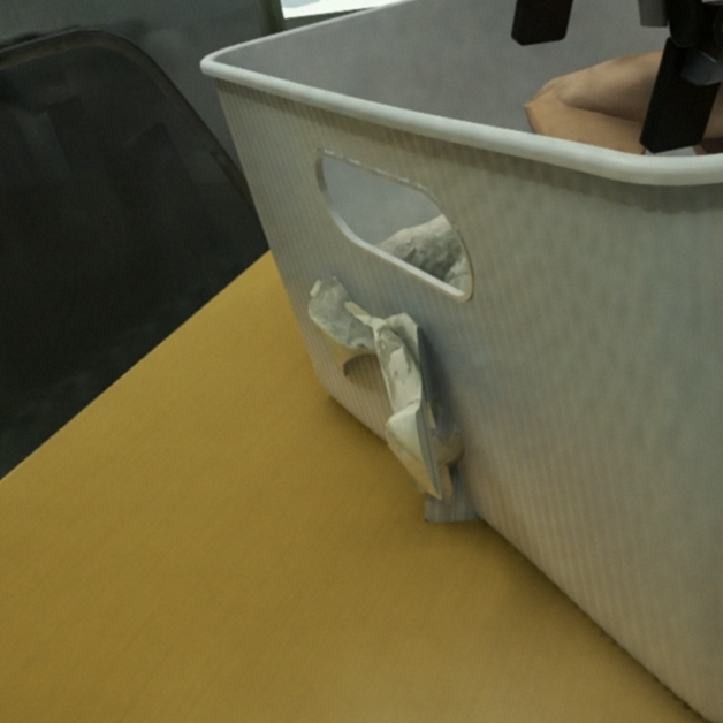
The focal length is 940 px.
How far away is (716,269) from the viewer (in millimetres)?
182

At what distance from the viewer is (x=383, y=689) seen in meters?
0.285

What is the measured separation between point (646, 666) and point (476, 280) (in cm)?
11.9

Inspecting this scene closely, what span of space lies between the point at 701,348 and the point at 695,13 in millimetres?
130

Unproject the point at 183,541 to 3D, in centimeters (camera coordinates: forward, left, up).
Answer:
(37.0, 6.9, -7.0)

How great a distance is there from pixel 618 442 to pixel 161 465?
248 millimetres

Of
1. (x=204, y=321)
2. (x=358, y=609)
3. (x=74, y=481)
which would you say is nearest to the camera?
(x=358, y=609)

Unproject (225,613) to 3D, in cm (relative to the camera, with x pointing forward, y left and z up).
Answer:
(32.9, 4.7, -8.7)

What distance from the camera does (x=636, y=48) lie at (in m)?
0.485

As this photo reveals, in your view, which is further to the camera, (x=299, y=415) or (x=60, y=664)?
(x=299, y=415)

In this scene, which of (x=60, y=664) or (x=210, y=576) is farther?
(x=210, y=576)

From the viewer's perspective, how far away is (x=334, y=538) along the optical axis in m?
0.354

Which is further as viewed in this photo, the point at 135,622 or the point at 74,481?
the point at 74,481

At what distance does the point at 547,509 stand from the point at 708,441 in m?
0.089

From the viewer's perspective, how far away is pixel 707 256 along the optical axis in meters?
0.181

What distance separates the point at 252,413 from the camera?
44.9 cm

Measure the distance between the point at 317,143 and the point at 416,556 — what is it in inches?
5.82

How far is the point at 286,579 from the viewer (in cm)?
33.8

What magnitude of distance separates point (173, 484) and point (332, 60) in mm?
198

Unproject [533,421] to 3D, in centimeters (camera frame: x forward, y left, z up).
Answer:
(27.1, -4.9, -1.7)

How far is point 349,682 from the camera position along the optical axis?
290 millimetres

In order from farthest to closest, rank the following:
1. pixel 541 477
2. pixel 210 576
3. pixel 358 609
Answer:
pixel 210 576 > pixel 358 609 > pixel 541 477

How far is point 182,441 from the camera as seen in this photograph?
0.438m
